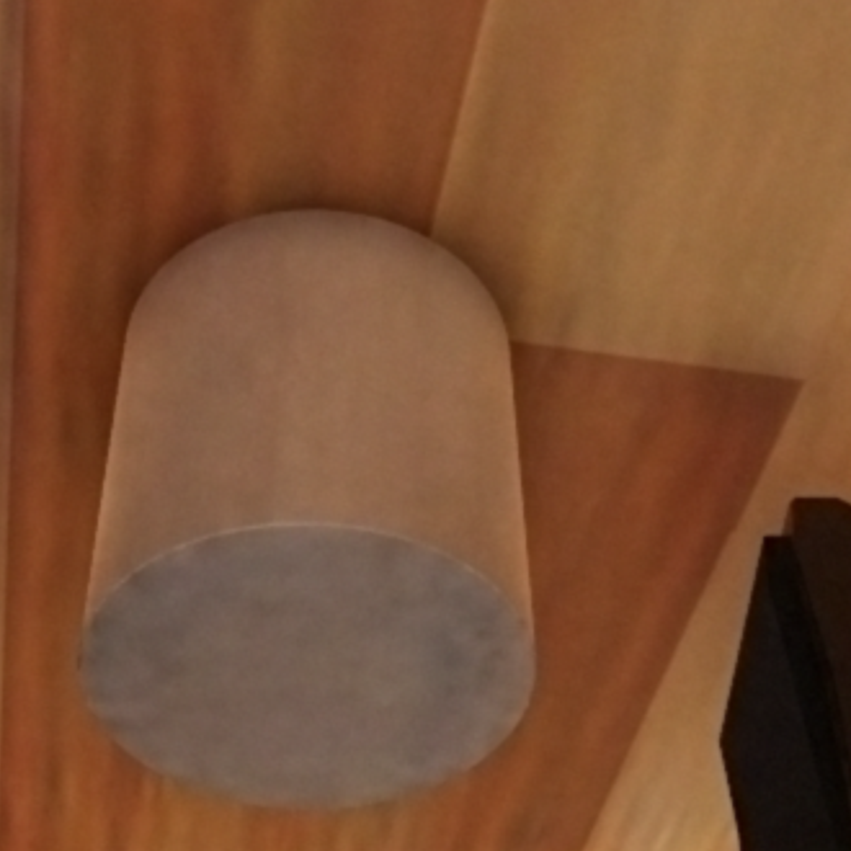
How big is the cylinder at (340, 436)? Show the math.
Physical size ≈ 4.0 cm
Opposite edges: (285, 806), (374, 216)
Size in the image = √((374 - 285)² + (806 - 216)²) = 597 px
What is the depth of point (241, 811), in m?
0.171
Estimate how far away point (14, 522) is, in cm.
14.2
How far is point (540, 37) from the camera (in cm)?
11.0
